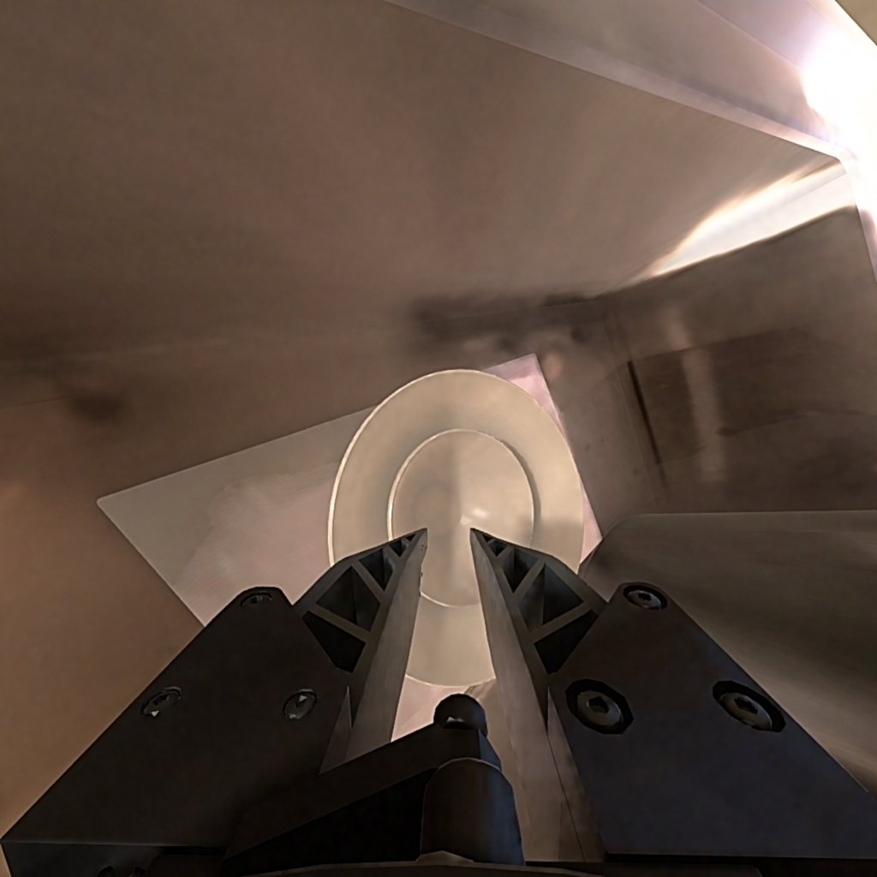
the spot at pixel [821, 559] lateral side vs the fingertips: right
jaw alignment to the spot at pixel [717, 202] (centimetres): 19.2 to the right and 17.7 up
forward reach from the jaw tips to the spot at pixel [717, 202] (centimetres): 16.6
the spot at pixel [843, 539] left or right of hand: right
